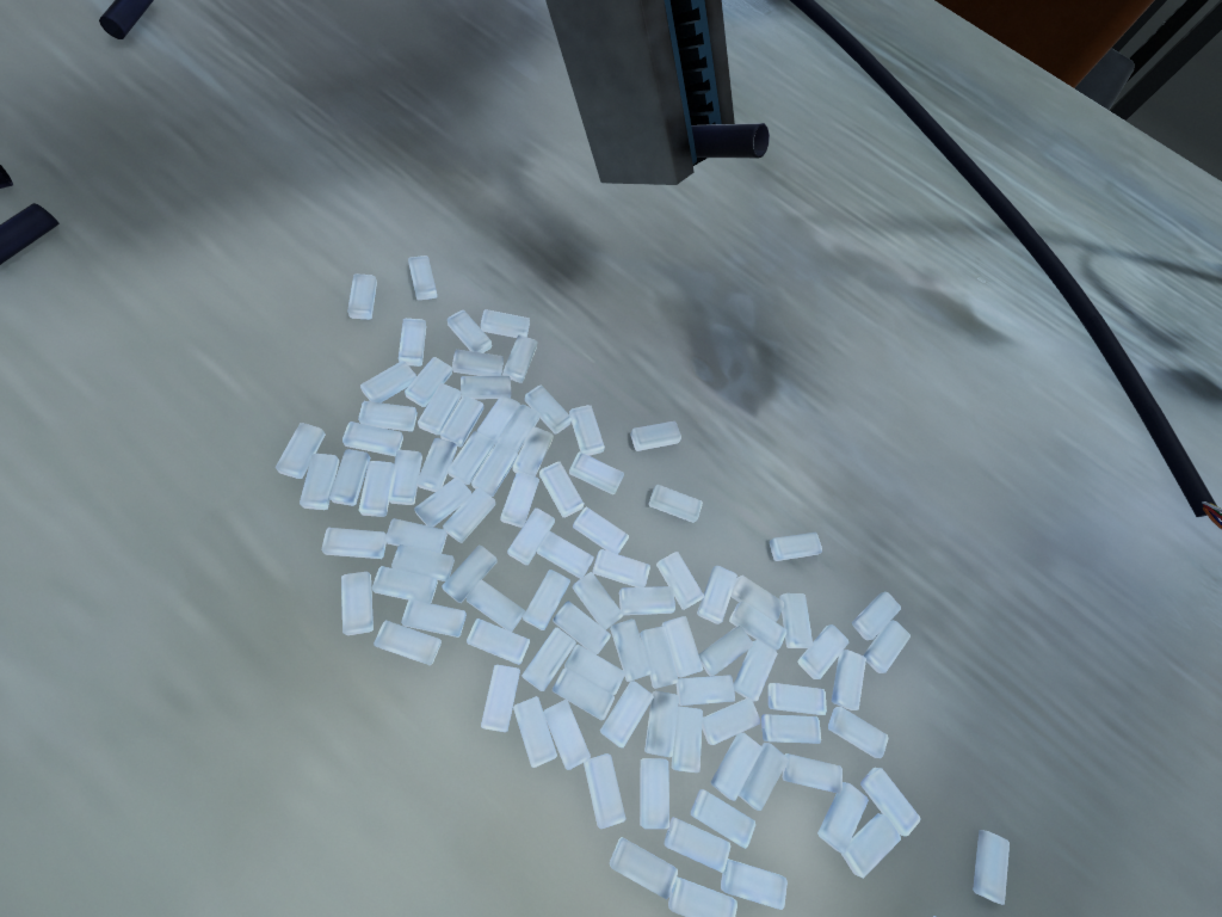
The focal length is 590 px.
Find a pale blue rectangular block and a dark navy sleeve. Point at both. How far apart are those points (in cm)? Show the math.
Pale blue rectangular block: at (605, 791), depth ≈ 11.9 cm
Dark navy sleeve: at (720, 143), depth ≈ 11.9 cm
Offset in the image plane ≈ 13.2 cm
Depth offset = 11.9 - 11.9 = 0.0 cm
Total distance = √(offset in the image plane² + depth offset²) = √(13.2² + 0.0²) = 13.2 cm
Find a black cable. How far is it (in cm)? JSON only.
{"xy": [1182, 465], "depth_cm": 18.0}
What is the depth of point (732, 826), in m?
0.12
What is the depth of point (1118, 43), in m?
1.29
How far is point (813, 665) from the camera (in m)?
0.14
